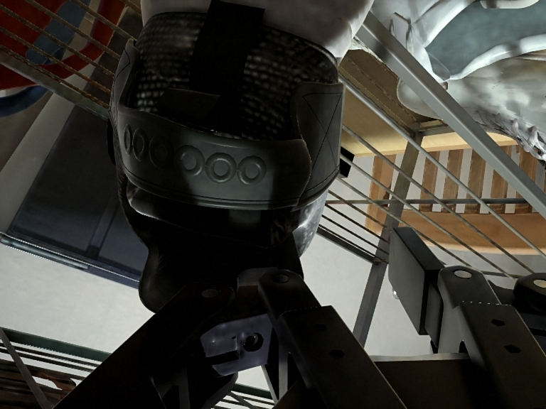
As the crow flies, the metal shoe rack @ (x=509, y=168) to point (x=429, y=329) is 0.161 m.
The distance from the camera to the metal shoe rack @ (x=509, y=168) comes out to 0.256 m.
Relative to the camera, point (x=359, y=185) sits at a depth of 1.205 m.
